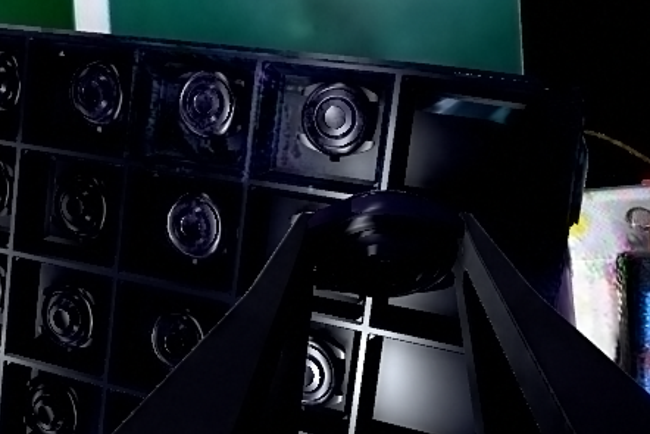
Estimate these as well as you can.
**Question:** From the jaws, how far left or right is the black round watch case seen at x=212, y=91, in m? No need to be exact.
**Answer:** Should be 0.09 m to the left.

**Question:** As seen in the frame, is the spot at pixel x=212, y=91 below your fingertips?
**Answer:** No.

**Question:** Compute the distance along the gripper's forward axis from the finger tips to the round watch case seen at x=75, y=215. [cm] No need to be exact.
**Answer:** I'd say 8 cm.

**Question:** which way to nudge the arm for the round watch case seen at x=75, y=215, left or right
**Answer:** The round watch case seen at x=75, y=215? left.

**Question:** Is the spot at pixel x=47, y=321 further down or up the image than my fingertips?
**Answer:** The spot at pixel x=47, y=321 is further down in the image.

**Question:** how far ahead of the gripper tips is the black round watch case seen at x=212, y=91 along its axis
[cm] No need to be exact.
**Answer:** Approximately 12 cm.

